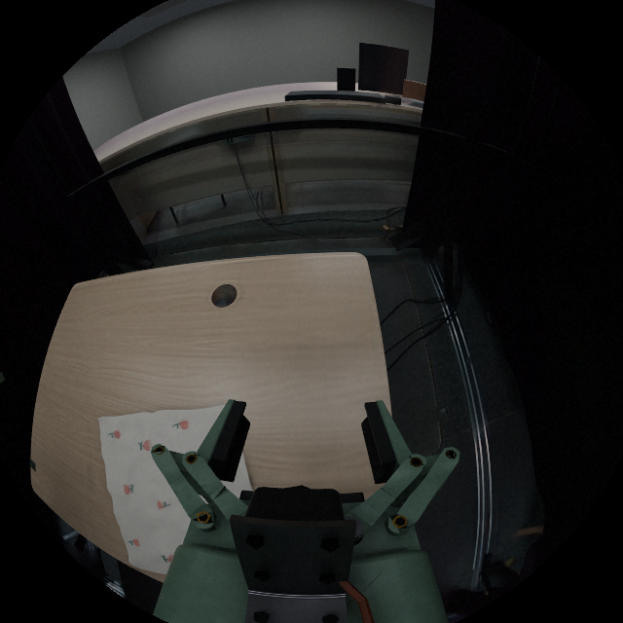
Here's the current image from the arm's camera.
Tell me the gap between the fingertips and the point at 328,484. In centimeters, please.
17.0 centimetres
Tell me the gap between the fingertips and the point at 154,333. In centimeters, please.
33.5 centimetres
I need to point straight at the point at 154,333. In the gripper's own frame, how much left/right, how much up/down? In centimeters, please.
left: 27.3 centimetres and down: 3.3 centimetres
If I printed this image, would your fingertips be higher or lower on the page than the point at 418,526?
higher
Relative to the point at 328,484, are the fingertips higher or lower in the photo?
higher
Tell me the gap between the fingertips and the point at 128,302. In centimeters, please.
45.0 centimetres
